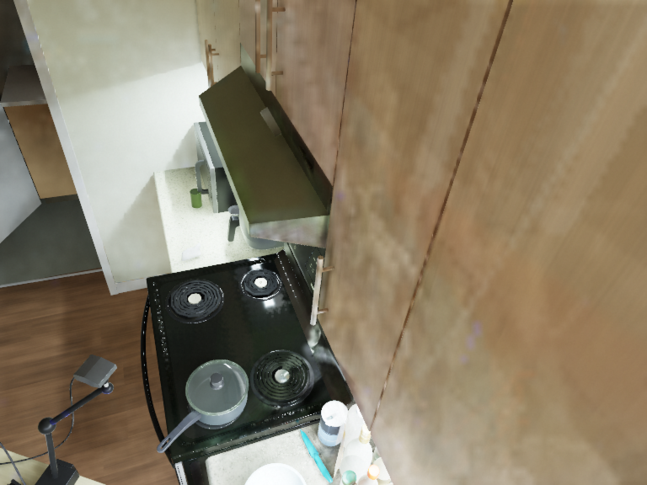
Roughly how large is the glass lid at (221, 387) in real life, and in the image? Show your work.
Physical span ≈ 19.1 cm
Opposite edges: (185, 387), (248, 387)
Span in the image = 248 − 185 = 63 px
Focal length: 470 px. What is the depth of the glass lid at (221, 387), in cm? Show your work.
Depth = focal length × physical span / span in the image = 470 × 19.1 / 63 = 142.5 cm
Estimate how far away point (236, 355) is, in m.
1.649
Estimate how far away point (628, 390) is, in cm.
35.8
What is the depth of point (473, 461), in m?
0.584
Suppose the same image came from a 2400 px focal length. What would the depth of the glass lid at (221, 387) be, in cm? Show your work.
Depth = focal length × physical span / span in the image = 2400 × 19.1 / 63 = 727.6 cm
